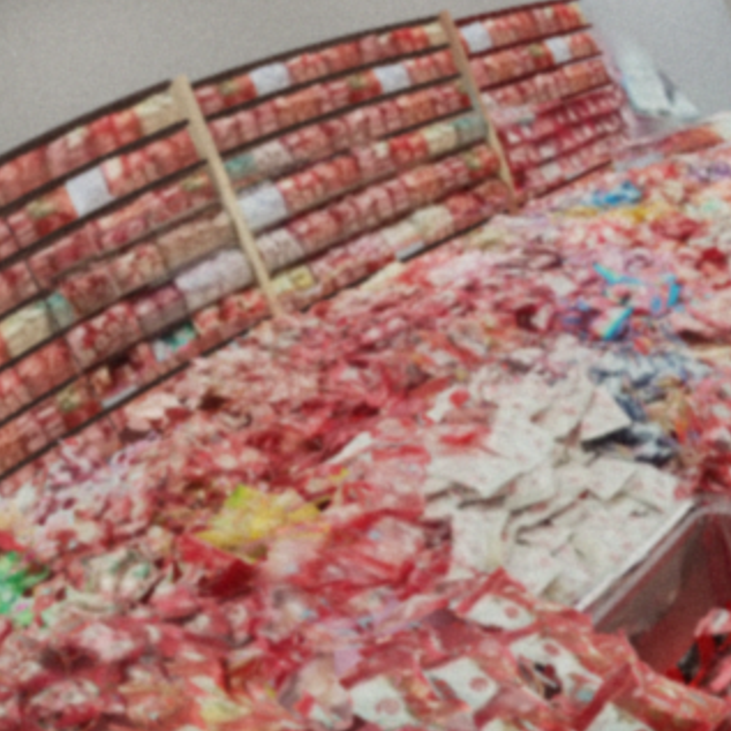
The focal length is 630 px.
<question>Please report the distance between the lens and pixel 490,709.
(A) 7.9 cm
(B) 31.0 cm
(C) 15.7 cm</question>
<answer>(B) 31.0 cm</answer>
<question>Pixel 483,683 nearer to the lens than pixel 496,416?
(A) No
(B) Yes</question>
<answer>(B) Yes</answer>
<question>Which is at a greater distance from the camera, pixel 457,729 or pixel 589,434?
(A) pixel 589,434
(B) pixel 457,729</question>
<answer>(A) pixel 589,434</answer>
